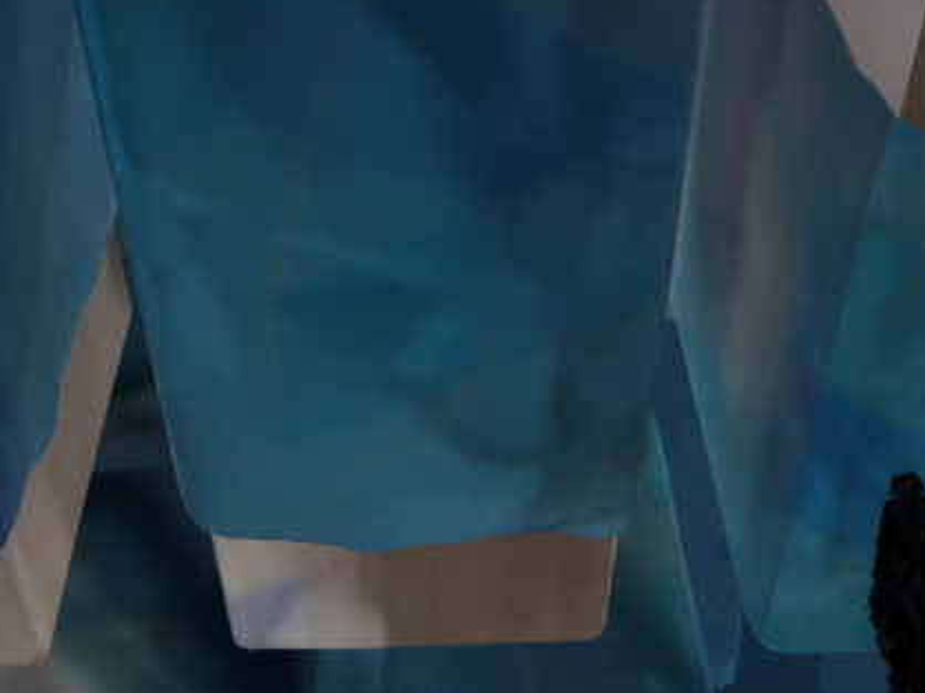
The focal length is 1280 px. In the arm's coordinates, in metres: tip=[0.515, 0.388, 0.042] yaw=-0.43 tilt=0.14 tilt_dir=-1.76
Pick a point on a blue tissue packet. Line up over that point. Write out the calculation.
Blue tissue packet: at (461, 315)
Where the gripper would land: (422, 224)
Gap right in the image ≈ 0.004 m
Gap up in the image ≈ -0.014 m
Image right, in the arm's axes = (cos(yaw), sin(yaw)) = (cos(-0.43), sin(-0.43)) = (0.909, -0.417)
Image up, in the arm's axes = (-sin(yaw), cos(yaw)) = (0.417, 0.909)
Move = gap right · image right + gap up · image up = 0.004 · (0.909, -0.417) + (-0.014) · (0.417, 0.909) = (-0.002, -0.014) m
Goal = tip + move = (0.515, 0.388) + (-0.002, -0.014) = (0.513, 0.374) m
Distance to move = √((-0.002)² + (-0.014)²) = 0.014 m
Lined up already (within 0.02 m)? 0.014 < 0.02, so yes
